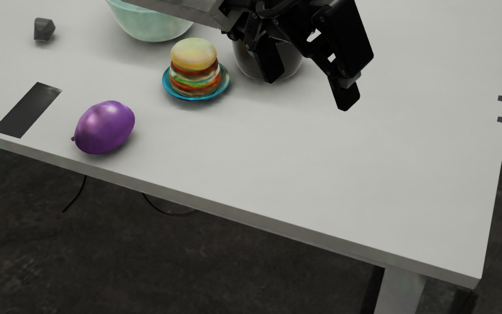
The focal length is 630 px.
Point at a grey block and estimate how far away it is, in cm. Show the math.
Location: (44, 34)
Edges: (44, 40), (45, 18)
Span in the image = √((45 - 44)² + (40 - 18)²) = 22 px
True span ≈ 3.5 cm
Distance from the camera = focal length × true span / span in the image = 630 × 3.5 / 22 = 100.2 cm
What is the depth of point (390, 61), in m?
0.946
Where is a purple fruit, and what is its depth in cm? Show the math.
Location: (98, 120)
Edges: (82, 151), (124, 105)
Span in the image = √((124 - 82)² + (151 - 105)²) = 62 px
True span ≈ 8.0 cm
Distance from the camera = focal length × true span / span in the image = 630 × 8.0 / 62 = 81.3 cm
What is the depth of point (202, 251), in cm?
166.5
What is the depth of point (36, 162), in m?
1.898
